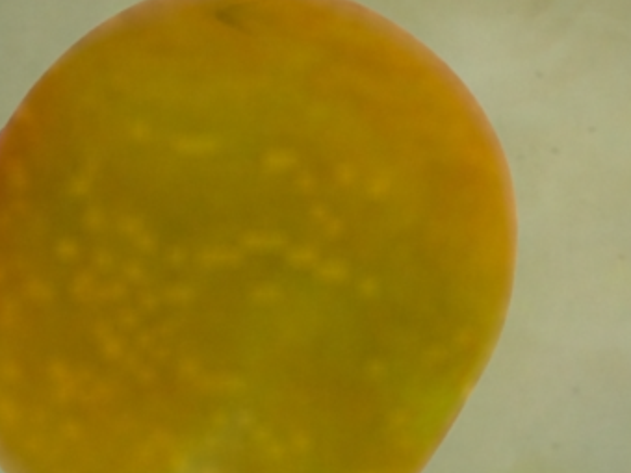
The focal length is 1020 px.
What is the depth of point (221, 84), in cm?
9.3
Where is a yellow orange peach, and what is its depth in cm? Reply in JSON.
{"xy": [153, 310], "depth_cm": 8.8}
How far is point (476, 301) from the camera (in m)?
0.10
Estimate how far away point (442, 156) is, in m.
0.10
